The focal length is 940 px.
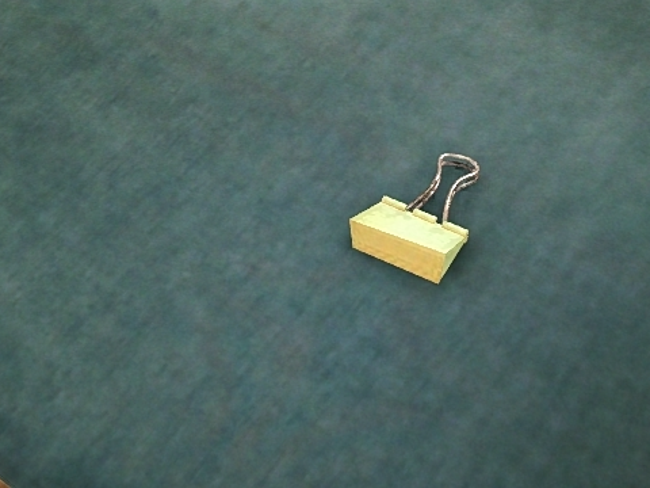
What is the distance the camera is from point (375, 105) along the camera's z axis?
0.369 m

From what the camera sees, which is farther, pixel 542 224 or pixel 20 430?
pixel 542 224

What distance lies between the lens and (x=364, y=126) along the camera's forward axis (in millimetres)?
362

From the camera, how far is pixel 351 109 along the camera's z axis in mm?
368

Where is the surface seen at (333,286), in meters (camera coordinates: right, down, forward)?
(0.003, 0.014, 0.317)

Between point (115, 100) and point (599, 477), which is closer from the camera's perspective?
point (599, 477)

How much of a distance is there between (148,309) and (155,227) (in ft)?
0.116

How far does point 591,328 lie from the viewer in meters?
0.302

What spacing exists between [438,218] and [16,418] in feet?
0.508

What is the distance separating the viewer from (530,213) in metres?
0.332

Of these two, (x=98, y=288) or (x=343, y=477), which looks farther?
(x=98, y=288)

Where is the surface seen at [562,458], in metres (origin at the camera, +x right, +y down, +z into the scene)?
(0.070, 0.063, 0.276)

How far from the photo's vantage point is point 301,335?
12.05 inches

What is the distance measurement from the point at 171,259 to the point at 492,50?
0.522 feet

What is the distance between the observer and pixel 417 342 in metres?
0.302

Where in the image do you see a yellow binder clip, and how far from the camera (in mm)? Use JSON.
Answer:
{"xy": [379, 239], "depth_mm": 317}

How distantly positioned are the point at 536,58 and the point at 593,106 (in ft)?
0.110

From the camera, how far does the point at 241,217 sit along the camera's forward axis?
0.337 metres
